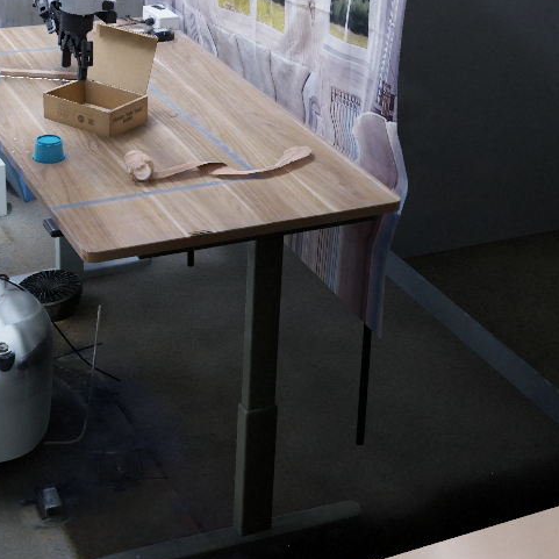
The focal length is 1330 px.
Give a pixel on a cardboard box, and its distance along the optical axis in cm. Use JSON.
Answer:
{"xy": [108, 105], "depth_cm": 331.4}

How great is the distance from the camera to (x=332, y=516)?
10.661 ft

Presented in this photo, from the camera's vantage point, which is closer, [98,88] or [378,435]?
[98,88]

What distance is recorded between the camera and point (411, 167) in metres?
4.427

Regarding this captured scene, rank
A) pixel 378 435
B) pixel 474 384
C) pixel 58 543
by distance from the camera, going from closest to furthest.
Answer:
pixel 58 543 → pixel 378 435 → pixel 474 384

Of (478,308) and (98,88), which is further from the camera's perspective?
(478,308)

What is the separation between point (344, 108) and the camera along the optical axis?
10.401ft

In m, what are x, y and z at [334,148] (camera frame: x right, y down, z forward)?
(0.131, -0.315, 3.167)

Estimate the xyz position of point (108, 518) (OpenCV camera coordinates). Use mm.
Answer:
(-411, 575, 3262)

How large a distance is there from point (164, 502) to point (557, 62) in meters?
2.145

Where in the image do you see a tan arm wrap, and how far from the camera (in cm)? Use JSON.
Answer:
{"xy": [144, 172], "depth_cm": 294.6}

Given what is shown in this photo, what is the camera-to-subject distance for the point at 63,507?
3294 millimetres

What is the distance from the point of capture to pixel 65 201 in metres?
2.824

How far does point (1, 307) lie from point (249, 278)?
0.877m

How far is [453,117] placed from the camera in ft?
14.476

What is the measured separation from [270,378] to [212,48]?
1.209 m

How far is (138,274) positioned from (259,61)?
1.125 metres

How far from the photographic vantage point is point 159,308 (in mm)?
4191

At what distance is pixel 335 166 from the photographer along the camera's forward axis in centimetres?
306.5
